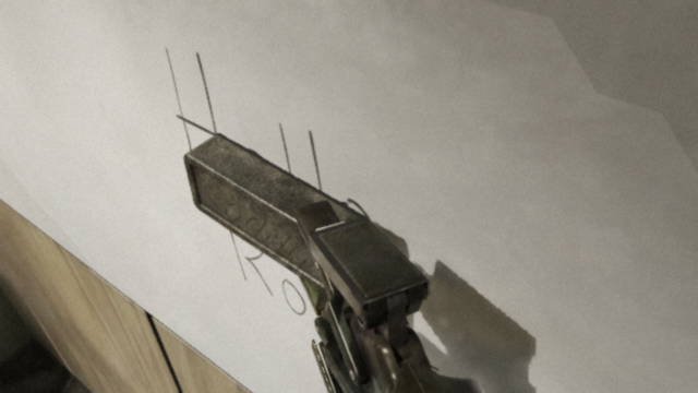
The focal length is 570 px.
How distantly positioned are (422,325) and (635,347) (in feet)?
0.48

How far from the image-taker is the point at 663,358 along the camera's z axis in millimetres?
282

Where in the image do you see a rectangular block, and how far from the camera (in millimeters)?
(265, 198), 332 millimeters

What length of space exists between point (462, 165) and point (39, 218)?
83.7 cm

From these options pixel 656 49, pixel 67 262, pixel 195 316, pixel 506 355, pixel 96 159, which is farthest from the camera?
pixel 67 262

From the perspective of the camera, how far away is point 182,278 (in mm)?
653

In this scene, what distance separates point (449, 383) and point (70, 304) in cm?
110.6

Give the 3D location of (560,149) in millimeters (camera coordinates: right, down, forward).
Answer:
(93, -21, 252)

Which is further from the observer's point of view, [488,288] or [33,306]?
[33,306]

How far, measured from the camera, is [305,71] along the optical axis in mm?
327

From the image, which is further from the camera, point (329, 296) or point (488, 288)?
point (488, 288)

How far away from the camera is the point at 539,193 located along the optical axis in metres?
0.27

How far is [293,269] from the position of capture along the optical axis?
13.86 inches

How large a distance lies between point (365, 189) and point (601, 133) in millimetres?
152

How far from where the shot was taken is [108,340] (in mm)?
1119

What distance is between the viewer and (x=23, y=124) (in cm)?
70.1

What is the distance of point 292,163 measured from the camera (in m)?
0.39

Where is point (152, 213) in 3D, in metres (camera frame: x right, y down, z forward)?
(-0.207, 0.018, 0.599)
